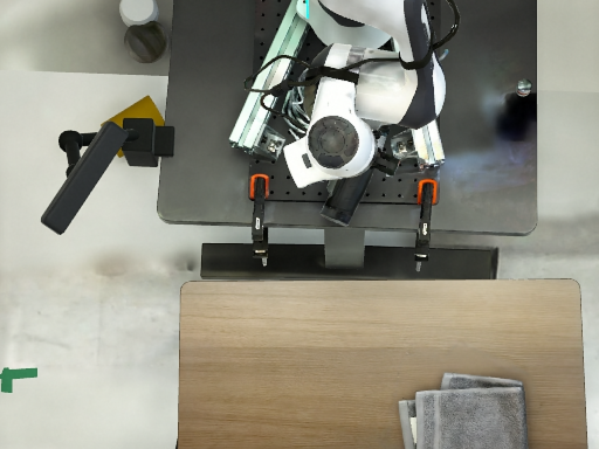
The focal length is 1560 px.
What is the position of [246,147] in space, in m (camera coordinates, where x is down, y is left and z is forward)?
(-0.121, 0.084, 2.467)

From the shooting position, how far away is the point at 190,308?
2.454 meters

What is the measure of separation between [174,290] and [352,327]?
818 millimetres

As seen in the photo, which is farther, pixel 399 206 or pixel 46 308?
pixel 46 308

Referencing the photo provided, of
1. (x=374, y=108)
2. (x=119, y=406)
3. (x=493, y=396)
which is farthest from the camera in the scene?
(x=119, y=406)

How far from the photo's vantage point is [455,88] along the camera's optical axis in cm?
252.7

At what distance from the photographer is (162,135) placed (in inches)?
98.68

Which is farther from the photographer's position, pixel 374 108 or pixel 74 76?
pixel 74 76

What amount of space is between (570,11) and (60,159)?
3.677ft

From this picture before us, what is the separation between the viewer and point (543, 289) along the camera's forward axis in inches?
96.41

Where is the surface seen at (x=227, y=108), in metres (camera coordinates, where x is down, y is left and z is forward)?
(-0.189, 0.117, 2.530)

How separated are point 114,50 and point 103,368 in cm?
68.0

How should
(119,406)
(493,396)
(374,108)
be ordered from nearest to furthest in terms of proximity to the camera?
(374,108) < (493,396) < (119,406)

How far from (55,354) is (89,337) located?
0.077 metres

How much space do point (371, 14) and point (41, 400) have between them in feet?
4.863

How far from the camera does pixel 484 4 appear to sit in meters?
2.562

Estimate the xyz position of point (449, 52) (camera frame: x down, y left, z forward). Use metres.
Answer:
(-0.281, -0.245, 2.543)

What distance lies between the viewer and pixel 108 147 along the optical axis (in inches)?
86.47

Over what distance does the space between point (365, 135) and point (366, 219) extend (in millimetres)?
409

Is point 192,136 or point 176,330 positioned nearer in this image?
point 192,136

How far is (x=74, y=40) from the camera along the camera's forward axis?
3.322 metres

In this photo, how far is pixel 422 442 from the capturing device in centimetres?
237.7

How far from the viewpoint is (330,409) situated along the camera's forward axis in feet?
7.911
